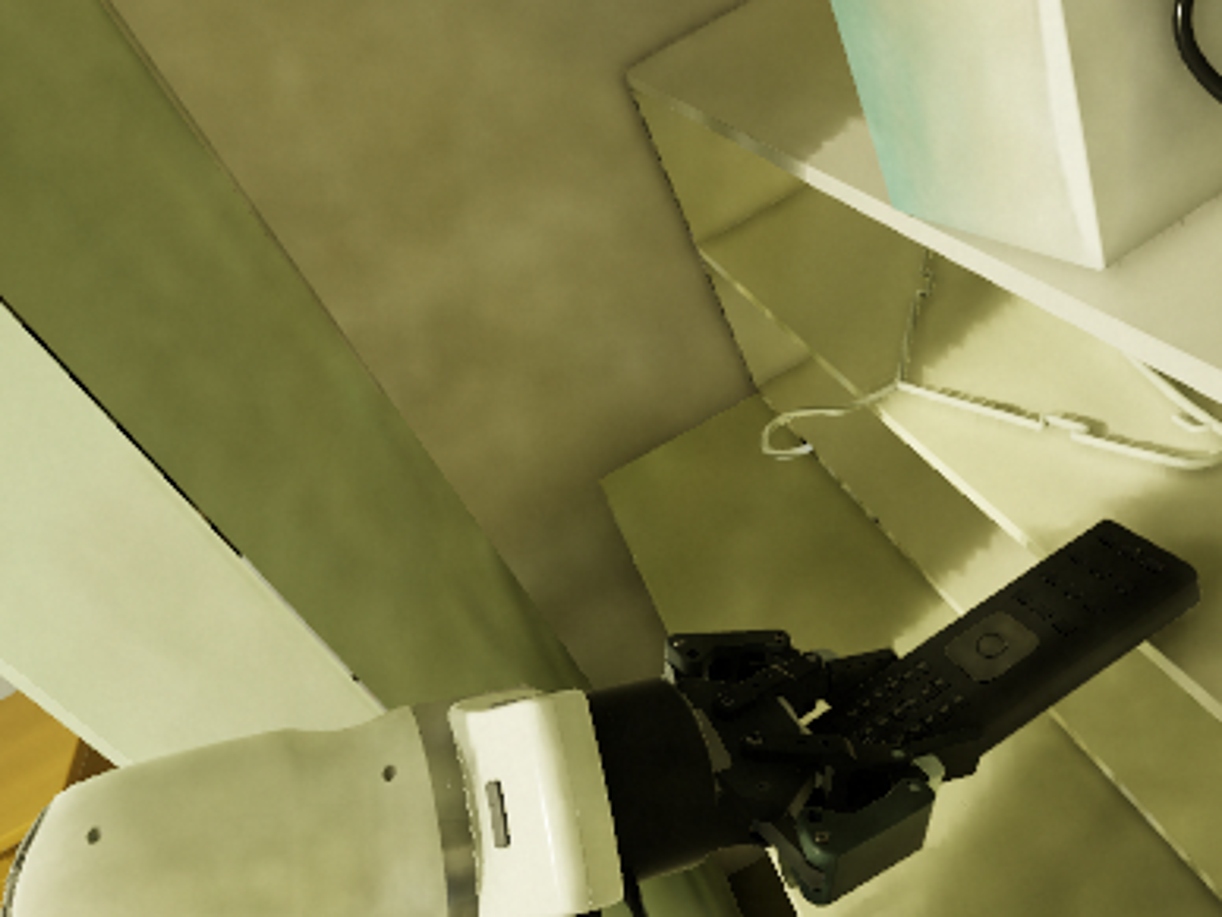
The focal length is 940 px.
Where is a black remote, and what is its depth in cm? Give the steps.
Pixel: (962, 666)
Edges: (972, 608), (1045, 711)
Size in pixels = √((1045 − 972)² + (711 − 608)²) = 126 px
Real size ≈ 5.4 cm
Distance = focal length × real size ÷ size in pixels = 940 × 5.4 ÷ 126 = 40.3 cm
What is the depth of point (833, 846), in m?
0.327
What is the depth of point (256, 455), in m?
0.556
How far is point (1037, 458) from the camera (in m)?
0.552
